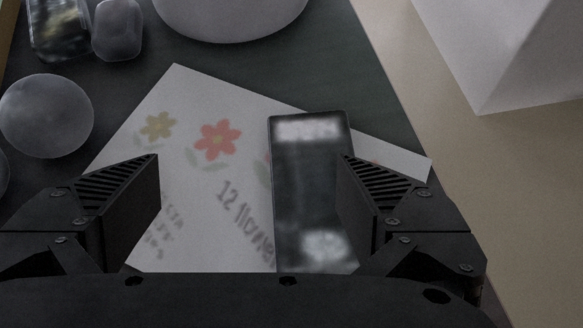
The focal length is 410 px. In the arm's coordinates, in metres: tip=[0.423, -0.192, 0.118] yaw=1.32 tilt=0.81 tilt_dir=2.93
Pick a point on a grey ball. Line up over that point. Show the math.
Grey ball: pixel (50, 113)
Going straight down, the gripper lands at: (257, 219)
Offset right in the picture ≈ -0.125 m
Offset up in the picture ≈ 0.054 m
Picture right, in the arm's axes = (cos(yaw), sin(yaw)) = (cos(1.32), sin(1.32)) = (0.248, 0.969)
Picture up, in the arm's axes = (-sin(yaw), cos(yaw)) = (-0.969, 0.248)
Move = offset right × picture right + offset up × picture up = -0.125 × (0.248, 0.969) + 0.054 × (-0.969, 0.248) = (-0.083, -0.108) m
Target = tip + move = (0.423, -0.192) + (-0.083, -0.108) = (0.340, -0.300) m
Length of the move = √((-0.083)² + (-0.108)²) = 0.136 m
Lined up before moving (within 0.02 m)? 0.136 ≥ 0.02, so no
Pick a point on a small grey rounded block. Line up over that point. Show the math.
Small grey rounded block: pixel (124, 16)
Going straight down, the gripper lands at: (257, 219)
Offset right in the picture ≈ -0.111 m
Offset up in the picture ≈ 0.170 m
Picture right, in the arm's axes = (cos(yaw), sin(yaw)) = (cos(1.32), sin(1.32)) = (0.248, 0.969)
Picture up, in the arm's axes = (-sin(yaw), cos(yaw)) = (-0.969, 0.248)
Move = offset right × picture right + offset up × picture up = -0.111 × (0.248, 0.969) + 0.170 × (-0.969, 0.248) = (-0.192, -0.065) m
Target = tip + move = (0.423, -0.192) + (-0.192, -0.065) = (0.231, -0.257) m
Length of the move = √((-0.192)² + (-0.065)²) = 0.203 m
Lined up before moving (within 0.02 m)? 0.203 ≥ 0.02, so no
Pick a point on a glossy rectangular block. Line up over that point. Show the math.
Glossy rectangular block: pixel (63, 34)
Going straight down, the gripper lands at: (257, 219)
Offset right in the picture ≈ -0.157 m
Offset up in the picture ≈ 0.153 m
Picture right, in the arm's axes = (cos(yaw), sin(yaw)) = (cos(1.32), sin(1.32)) = (0.248, 0.969)
Picture up, in the arm's axes = (-sin(yaw), cos(yaw)) = (-0.969, 0.248)
Move = offset right × picture right + offset up × picture up = -0.157 × (0.248, 0.969) + 0.153 × (-0.969, 0.248) = (-0.187, -0.114) m
Target = tip + move = (0.423, -0.192) + (-0.187, -0.114) = (0.236, -0.306) m
Length of the move = √((-0.187)² + (-0.114)²) = 0.219 m
Lined up before moving (within 0.02 m)? 0.219 ≥ 0.02, so no
